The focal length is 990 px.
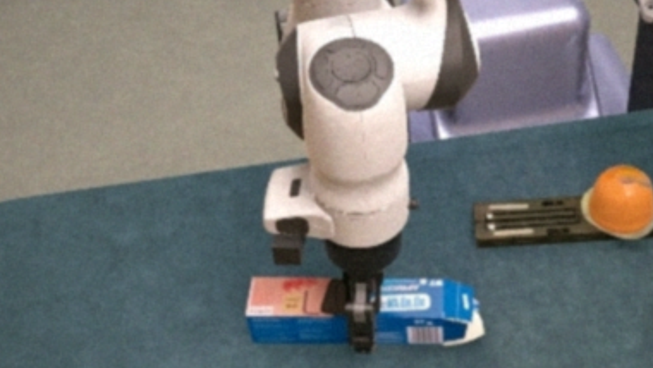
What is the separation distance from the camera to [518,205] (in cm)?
111.6

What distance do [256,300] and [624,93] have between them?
95.9cm

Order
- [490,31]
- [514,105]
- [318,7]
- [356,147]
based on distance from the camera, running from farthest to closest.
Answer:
1. [514,105]
2. [490,31]
3. [318,7]
4. [356,147]

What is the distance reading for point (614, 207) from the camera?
1.051m

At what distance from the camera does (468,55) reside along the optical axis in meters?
0.869

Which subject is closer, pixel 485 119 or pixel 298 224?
pixel 298 224

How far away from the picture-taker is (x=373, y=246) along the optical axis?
89.7cm

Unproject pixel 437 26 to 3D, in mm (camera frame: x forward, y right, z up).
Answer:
(858, 96, 137)

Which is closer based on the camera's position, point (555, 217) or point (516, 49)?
point (555, 217)

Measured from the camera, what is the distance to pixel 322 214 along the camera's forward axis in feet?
2.850

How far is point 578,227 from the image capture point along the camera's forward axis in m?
1.084

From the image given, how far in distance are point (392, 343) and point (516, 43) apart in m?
0.504

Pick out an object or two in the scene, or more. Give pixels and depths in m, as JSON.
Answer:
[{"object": "orange jelly cup", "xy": [617, 210], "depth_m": 1.051}, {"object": "biscuit box", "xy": [275, 312], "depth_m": 1.014}, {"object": "folded laptop stand", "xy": [555, 224], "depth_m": 1.091}]

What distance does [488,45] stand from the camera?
52.33 inches

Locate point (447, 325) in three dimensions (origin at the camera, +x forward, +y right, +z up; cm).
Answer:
(99.2, 12.1, -14.2)

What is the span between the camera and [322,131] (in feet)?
2.607

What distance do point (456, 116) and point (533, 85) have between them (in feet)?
0.384

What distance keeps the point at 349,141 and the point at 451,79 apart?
13.3cm
